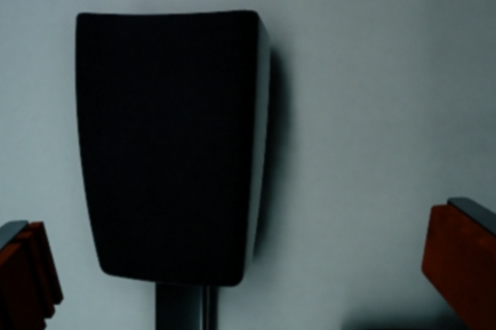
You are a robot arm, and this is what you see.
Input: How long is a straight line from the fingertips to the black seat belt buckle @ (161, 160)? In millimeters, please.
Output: 43
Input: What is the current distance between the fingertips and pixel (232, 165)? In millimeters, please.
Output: 34
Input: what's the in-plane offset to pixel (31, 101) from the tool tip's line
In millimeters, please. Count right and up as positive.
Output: [-71, 15]
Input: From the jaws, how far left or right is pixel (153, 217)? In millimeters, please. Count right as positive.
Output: -23
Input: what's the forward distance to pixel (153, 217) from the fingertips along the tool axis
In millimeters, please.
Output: 36
